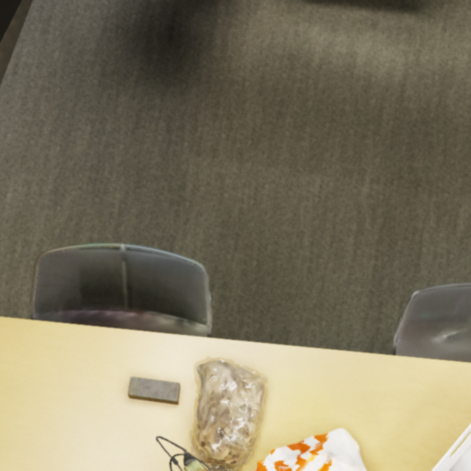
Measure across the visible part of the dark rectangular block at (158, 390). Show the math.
Real size ~ 12.7 cm
Opposite edges: (128, 387), (179, 393)
Apparent size = sqrt((179 - 128)**2 + (393 - 387)**2) = 51 px
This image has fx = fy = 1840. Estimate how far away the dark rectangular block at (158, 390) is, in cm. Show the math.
Distance = focal length * real size / apparent size = 1840 * 12.7 / 51 = 458.2 cm
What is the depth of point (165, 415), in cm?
457.1
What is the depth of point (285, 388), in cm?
459.0
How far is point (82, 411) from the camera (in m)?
4.58
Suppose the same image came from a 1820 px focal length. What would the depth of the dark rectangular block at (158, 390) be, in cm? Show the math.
Distance = focal length * real size / apparent size = 1820 * 12.7 / 51 = 453.2 cm
